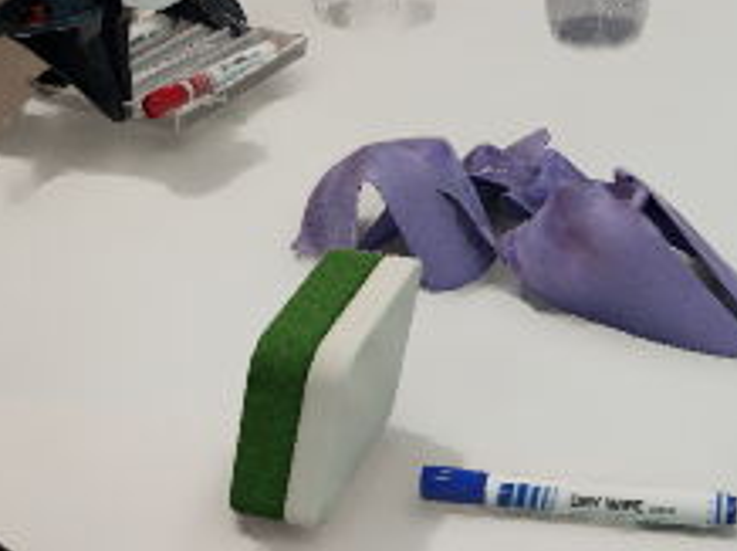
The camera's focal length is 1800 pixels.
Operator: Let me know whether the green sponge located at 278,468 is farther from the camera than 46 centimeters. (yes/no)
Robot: yes
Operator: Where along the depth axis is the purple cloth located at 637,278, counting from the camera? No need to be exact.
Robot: 89 centimeters from the camera.
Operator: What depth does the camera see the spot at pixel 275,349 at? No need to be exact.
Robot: I'd estimate 73 centimeters.
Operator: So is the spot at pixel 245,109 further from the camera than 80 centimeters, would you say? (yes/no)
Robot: yes
